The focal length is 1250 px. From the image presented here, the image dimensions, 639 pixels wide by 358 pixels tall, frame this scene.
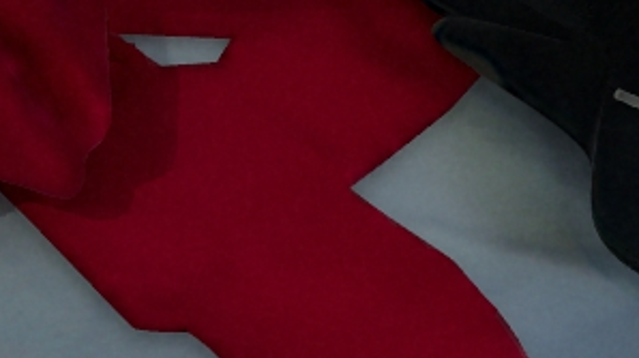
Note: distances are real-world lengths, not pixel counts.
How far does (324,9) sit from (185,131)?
0.474 ft

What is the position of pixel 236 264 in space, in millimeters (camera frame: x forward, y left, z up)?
(442, 29, -30)

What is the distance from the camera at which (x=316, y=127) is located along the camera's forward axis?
527mm

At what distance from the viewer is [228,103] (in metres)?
0.517

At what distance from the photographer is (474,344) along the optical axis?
0.454 meters

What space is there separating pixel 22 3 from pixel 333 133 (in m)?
0.175

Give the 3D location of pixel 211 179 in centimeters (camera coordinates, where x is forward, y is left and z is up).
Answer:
(47.3, 4.1, 0.0)

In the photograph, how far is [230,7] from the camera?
22.79 inches

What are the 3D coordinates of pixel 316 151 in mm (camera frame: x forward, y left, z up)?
(509, 1, 11)

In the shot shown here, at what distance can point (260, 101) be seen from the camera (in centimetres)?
52.7

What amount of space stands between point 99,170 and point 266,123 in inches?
3.39

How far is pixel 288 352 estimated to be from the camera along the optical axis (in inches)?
16.43

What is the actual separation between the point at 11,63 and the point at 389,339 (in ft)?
0.529

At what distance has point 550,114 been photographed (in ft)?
1.956

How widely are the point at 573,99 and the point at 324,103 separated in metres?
0.124

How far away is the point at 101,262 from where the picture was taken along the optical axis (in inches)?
16.41

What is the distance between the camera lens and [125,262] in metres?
0.420
